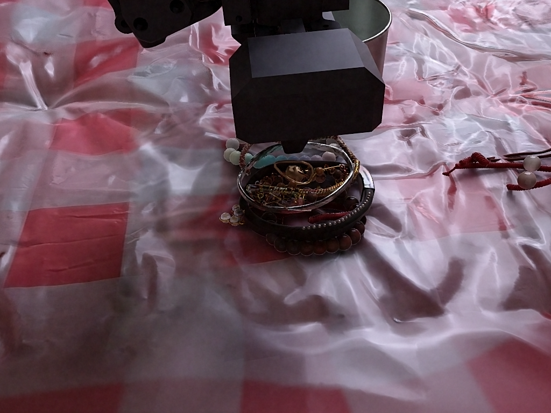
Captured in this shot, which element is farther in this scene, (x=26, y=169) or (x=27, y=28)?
(x=27, y=28)

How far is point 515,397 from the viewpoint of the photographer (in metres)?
0.232

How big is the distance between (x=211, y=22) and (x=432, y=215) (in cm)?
29.8

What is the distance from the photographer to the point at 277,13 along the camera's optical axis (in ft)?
0.807

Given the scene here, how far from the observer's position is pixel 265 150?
33.3cm

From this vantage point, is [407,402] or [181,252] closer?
[407,402]

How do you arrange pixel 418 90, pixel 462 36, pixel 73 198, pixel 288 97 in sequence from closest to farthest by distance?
pixel 288 97 < pixel 73 198 < pixel 418 90 < pixel 462 36

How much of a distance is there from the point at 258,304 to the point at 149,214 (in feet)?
0.311

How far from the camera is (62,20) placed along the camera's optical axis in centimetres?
50.9

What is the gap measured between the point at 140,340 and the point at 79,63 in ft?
0.945

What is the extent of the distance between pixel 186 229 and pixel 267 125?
4.63 inches

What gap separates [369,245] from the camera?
0.295 m

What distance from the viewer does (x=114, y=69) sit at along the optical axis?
441 millimetres

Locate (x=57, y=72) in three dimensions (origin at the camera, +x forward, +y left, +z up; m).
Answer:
(0.448, 0.186, 0.115)

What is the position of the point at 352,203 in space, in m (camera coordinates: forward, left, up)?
(0.310, -0.046, 0.002)

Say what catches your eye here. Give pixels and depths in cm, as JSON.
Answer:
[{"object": "brown bead bracelet", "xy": [354, 234], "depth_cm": 29.2}, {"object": "braided bracelet", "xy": [295, 177], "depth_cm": 32.1}, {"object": "silver bangle", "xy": [323, 148], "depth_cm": 33.5}, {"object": "black studded bracelet", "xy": [303, 231], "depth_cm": 28.4}]

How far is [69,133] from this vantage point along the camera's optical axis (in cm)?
37.9

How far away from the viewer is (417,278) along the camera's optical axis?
0.907 ft
